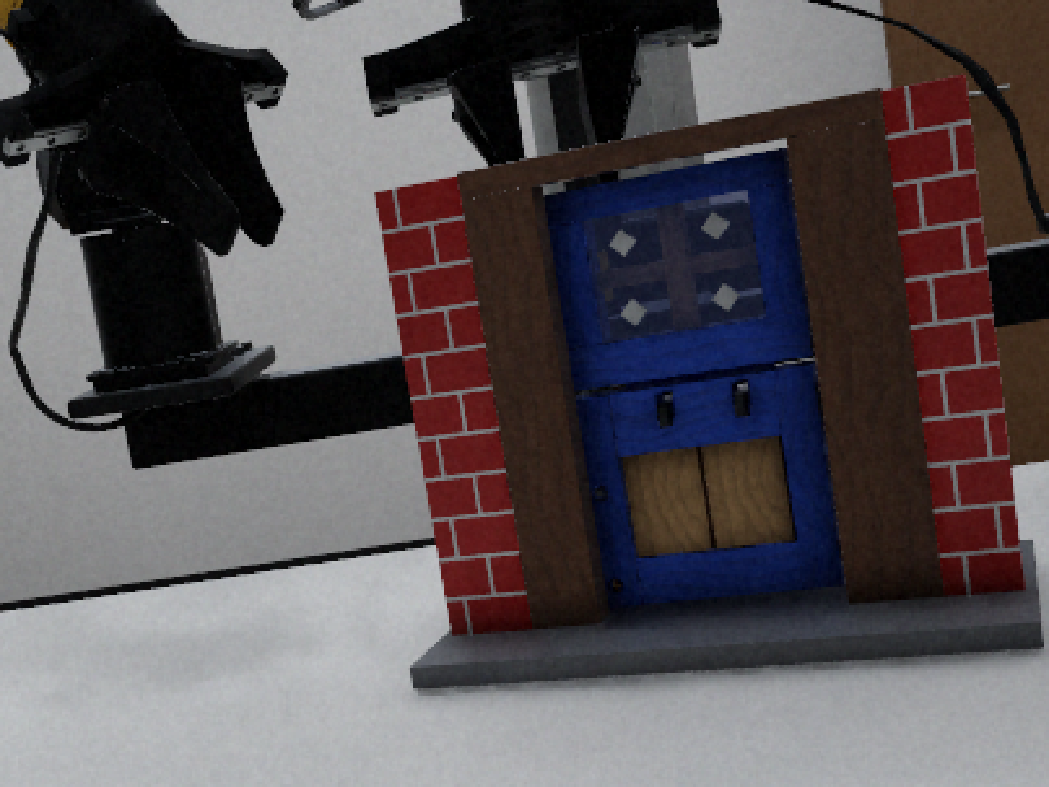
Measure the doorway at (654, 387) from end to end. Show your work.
Actual size ~ 20.7 cm
Opposite edges: (413, 406), (999, 362)
Apparent size = sqrt((999 - 413)**2 + (406 - 362)**2) = 588 px
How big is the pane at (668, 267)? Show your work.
Actual size ~ 5.9 cm
Opposite edges: (592, 280), (755, 254)
Apparent size = sqrt((755 - 592)**2 + (280 - 254)**2) = 165 px
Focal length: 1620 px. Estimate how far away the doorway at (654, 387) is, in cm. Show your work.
Depth = focal length * actual size / apparent size = 1620 * 20.7 / 588 = 57.0 cm
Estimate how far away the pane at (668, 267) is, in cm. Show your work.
Depth = focal length * actual size / apparent size = 1620 * 5.9 / 165 = 57.9 cm
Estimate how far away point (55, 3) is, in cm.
69.2
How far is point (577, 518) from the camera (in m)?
0.609
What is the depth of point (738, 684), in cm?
54.5
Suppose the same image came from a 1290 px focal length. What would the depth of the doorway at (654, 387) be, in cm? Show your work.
Depth = focal length * actual size / apparent size = 1290 * 20.7 / 588 = 45.4 cm
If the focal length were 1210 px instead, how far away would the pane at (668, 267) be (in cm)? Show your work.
Depth = focal length * actual size / apparent size = 1210 * 5.9 / 165 = 43.3 cm
